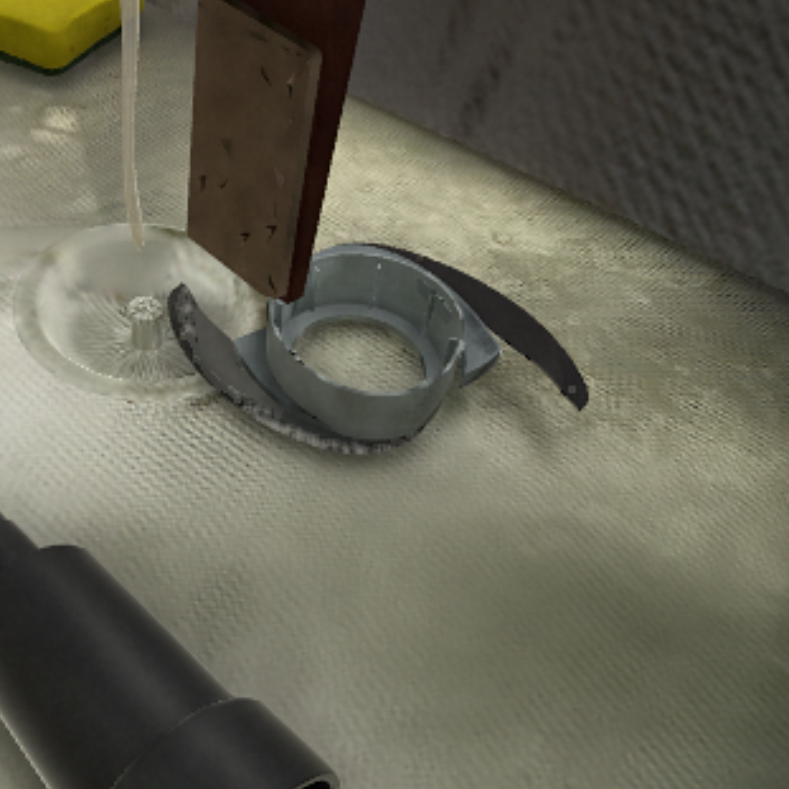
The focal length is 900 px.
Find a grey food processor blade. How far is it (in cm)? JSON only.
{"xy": [432, 310], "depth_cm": 29.4}
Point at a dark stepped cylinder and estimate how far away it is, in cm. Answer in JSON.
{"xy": [100, 683], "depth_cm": 17.3}
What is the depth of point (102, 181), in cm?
35.4
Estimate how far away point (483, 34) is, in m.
0.366
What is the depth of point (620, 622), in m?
0.241
